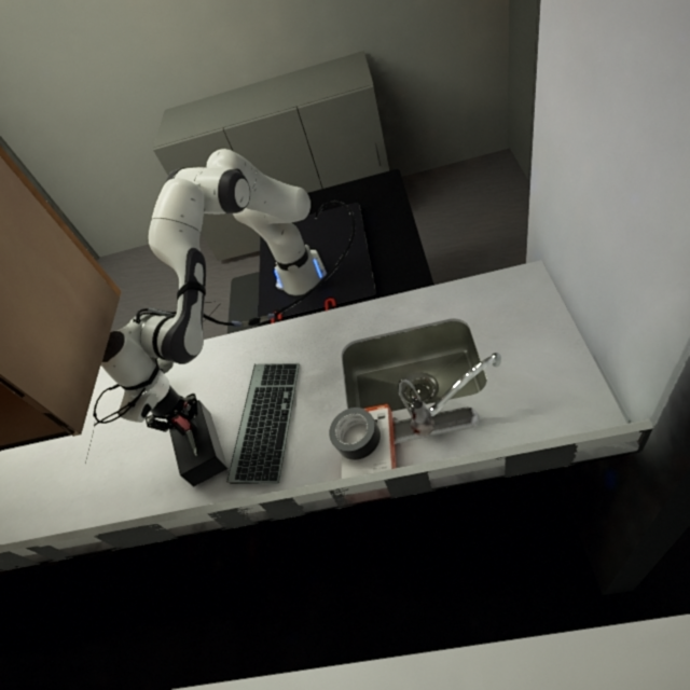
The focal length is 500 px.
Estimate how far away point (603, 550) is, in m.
1.549
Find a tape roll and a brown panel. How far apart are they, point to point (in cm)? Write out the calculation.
Tape roll: at (354, 451), depth: about 115.2 cm
Brown panel: at (4, 157), depth: about 81.1 cm
Difference in the image plane: about 79.4 cm
Depth difference = 115.2 - 81.1 = 34.1 cm
Total distance = sqrt(difference in the image plane^2 + depth difference^2) = sqrt(79.4^2 + 34.1^2) = 86.4 cm
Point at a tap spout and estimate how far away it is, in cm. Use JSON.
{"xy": [494, 359], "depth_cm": 116.4}
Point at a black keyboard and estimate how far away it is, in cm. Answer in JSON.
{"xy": [271, 425], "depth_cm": 135.0}
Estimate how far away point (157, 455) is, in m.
1.394
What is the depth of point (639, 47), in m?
0.768
